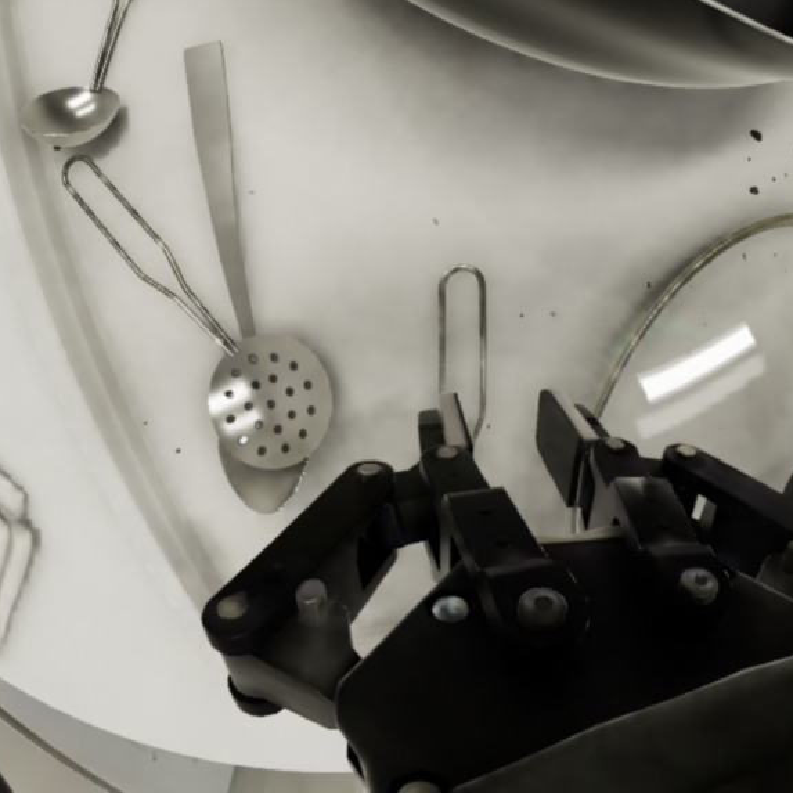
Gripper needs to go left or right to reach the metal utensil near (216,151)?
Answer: left
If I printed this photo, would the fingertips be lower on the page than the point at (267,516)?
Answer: nope
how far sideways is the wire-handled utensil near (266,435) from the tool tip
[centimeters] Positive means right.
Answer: -8.1
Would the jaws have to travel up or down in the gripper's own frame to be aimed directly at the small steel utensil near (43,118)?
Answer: up
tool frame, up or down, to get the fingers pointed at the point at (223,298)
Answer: up
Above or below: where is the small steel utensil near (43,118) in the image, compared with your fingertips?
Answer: above
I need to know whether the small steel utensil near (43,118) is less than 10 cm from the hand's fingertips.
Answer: nope
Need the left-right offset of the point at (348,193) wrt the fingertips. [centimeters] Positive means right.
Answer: -5.0
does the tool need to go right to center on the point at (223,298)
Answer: nope
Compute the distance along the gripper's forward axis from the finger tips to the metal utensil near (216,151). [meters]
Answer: 0.027
